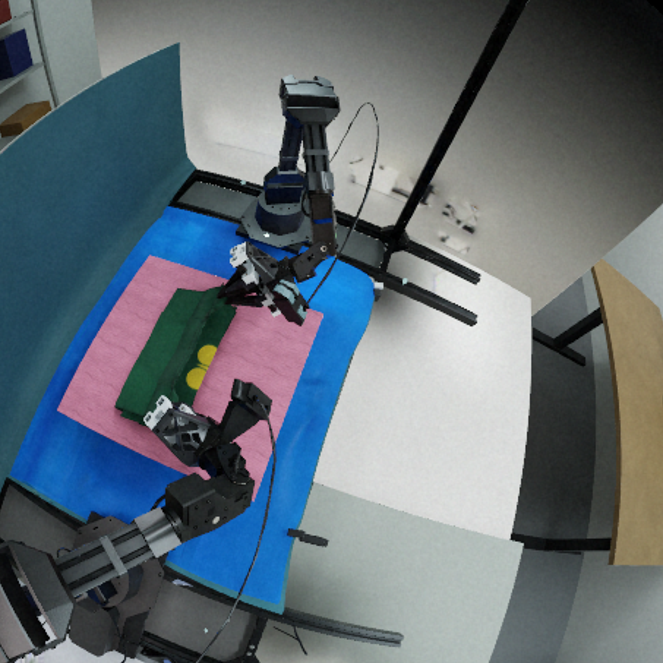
[request] Find the distance between the point at [290, 616] and the board near [163, 275]. I need it in inches.
[reply] Around 30.8 inches.
[request] For my depth test, please say which of the point at [204, 423] and the board near [163, 275] is the farther object.
[reply] Probably the board near [163, 275].
[request] I'm trying to figure out if the point at [211, 340] or the point at [397, 229] is closer to the camera. Which?
[reply] Should be the point at [211, 340].
